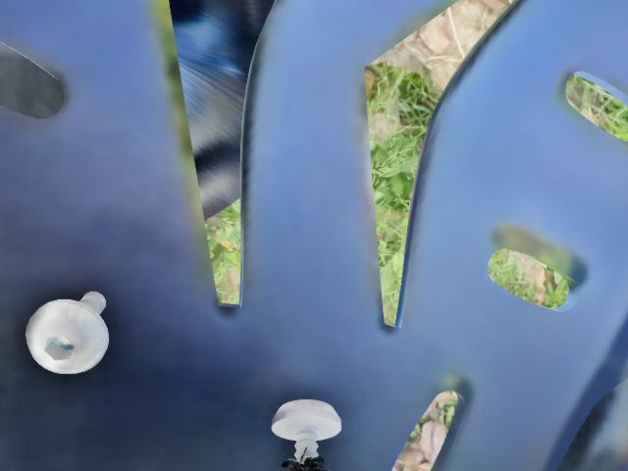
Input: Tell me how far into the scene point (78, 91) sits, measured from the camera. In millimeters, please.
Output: 94
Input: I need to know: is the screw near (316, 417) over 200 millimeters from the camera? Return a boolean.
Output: false
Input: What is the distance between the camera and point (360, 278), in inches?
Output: 4.3
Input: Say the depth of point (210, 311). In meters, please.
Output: 0.104
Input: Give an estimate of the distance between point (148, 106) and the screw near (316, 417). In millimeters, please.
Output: 56
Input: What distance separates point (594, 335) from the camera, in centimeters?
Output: 12.4
